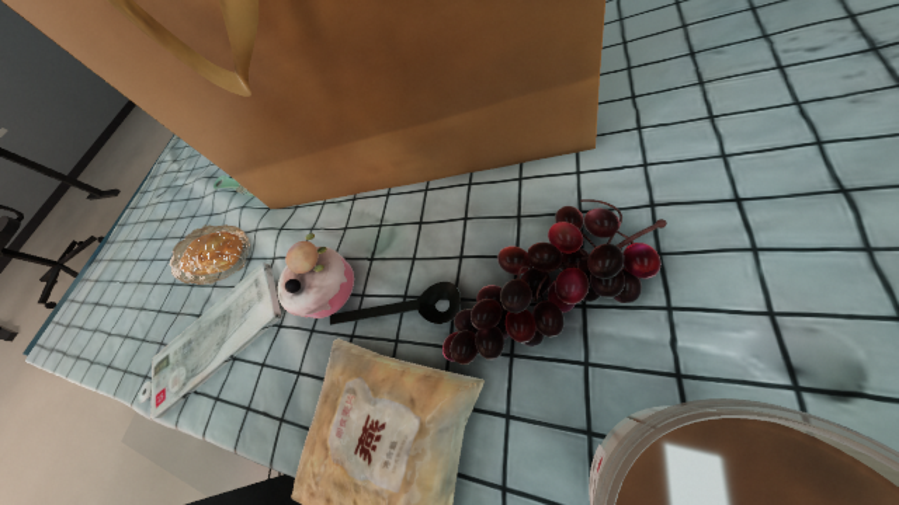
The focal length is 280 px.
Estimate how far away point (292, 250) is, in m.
0.24
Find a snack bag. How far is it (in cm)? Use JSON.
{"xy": [372, 413], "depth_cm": 19.2}
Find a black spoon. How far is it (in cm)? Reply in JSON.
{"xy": [437, 292], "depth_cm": 23.9}
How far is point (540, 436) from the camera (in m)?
0.17
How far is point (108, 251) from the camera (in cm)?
53.5
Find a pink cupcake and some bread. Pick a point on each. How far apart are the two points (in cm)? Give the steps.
Pink cupcake: pixel (311, 293), depth ≈ 24.1 cm
Bread: pixel (225, 253), depth ≈ 33.3 cm
Offset in the image plane ≈ 15.0 cm
Depth offset = 33.3 - 24.1 = 9.2 cm
Straight-line distance = √(offset in the image plane² + depth offset²) = √(15.0² + 9.2²) = 17.6 cm
